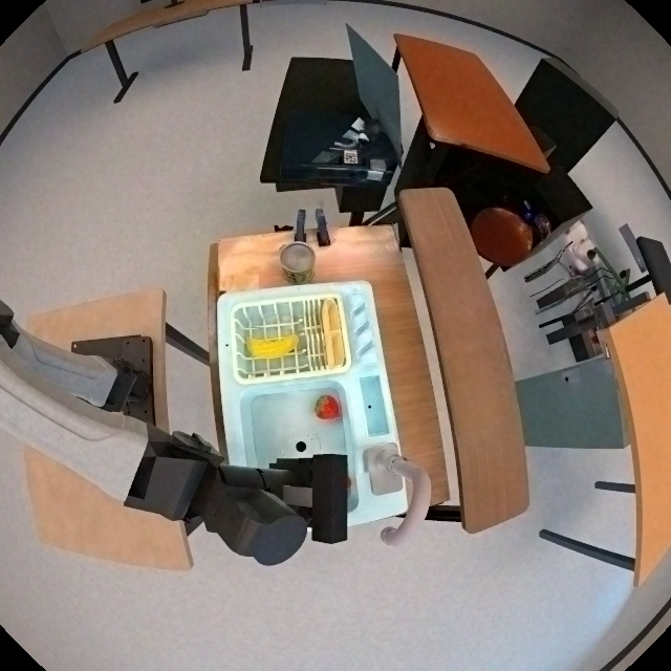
**How distant is the stool located at <502, 242> from the gray faucet spout located at <419, 502>?**
about 109.9 centimetres

**check: width of the yellow dish rack located at <329, 307> < 11 centimetres? Answer yes or no.**
no

**Can you tell me which is farther away, the gray faucet located at <382, 477> or the yellow dish rack located at <329, 307>?**
the yellow dish rack

